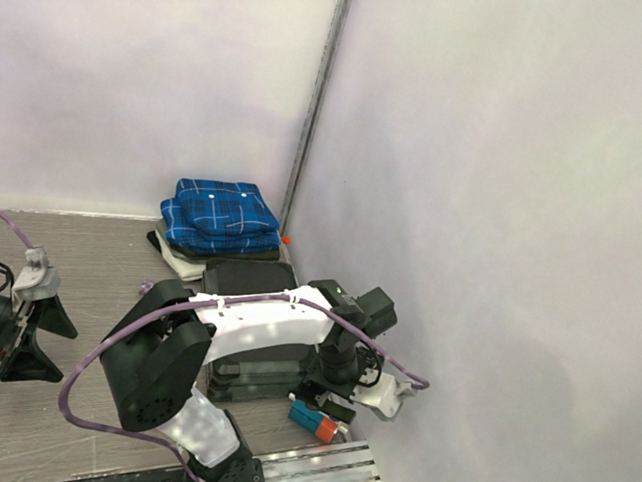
nearest pick (the white folded cloth located at x=181, y=266, point x=385, y=178): Point x=385, y=178.
camera depth of the blue plaid folded shirt located at x=264, y=242: 43.8 inches.
the blue plaid folded shirt located at x=264, y=242 ↔ point x=327, y=237 distance: 6.1 inches.
point x=158, y=241 z-depth: 45.9 inches.
point x=385, y=178 to the white folded cloth located at x=181, y=266 dist: 21.1 inches.
direct distance point x=622, y=469–point x=158, y=241: 41.5 inches.
